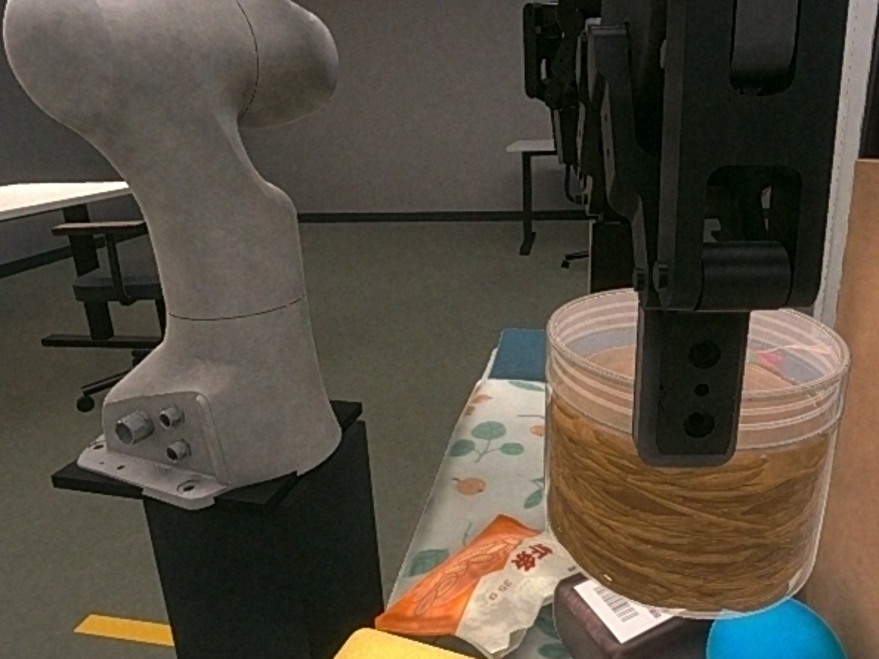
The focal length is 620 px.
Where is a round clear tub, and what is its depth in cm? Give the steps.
Position in the image: (618, 543)
Edge pixels: (543, 486), (821, 525)
Span in pixels = √((821 − 543)² + (525 − 486)²) = 281 px
Real span ≈ 7.5 cm
Depth = focal length × real span / span in pixels = 620 × 7.5 / 281 = 16.5 cm
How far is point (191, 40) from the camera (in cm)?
40.3
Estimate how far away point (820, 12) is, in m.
0.093
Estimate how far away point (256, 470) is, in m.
0.500
